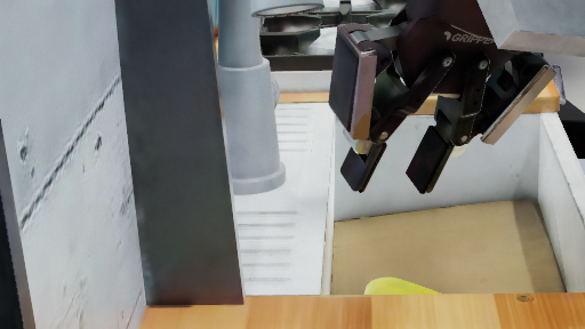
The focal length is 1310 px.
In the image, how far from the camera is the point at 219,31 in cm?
76.5

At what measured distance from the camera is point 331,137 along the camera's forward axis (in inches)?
34.40

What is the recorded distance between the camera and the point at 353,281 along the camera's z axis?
895 millimetres

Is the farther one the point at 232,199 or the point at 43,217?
the point at 232,199

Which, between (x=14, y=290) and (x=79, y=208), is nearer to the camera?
(x=14, y=290)

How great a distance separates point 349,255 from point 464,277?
10.2 cm

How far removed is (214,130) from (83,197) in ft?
0.332

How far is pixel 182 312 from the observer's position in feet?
2.072

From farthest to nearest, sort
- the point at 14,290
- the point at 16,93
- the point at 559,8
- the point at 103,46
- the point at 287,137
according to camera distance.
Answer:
the point at 287,137 → the point at 559,8 → the point at 103,46 → the point at 16,93 → the point at 14,290

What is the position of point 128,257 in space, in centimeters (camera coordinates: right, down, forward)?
(-7.5, 4.3, 60.2)

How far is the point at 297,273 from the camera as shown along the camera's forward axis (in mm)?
670

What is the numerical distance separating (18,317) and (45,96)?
0.701 feet

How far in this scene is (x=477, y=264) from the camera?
0.881 metres

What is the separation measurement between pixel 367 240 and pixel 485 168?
3.99 inches

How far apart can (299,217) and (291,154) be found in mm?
109

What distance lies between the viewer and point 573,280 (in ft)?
2.614

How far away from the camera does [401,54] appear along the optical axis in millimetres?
716

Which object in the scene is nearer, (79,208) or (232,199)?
(79,208)

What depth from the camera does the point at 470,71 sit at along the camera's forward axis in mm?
734

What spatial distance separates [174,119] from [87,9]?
8.5cm

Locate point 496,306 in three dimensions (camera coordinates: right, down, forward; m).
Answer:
(0.098, 0.068, 0.626)

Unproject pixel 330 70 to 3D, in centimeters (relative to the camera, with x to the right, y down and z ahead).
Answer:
(2.9, -7.0, 97.4)

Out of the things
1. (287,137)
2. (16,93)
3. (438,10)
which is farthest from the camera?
(287,137)
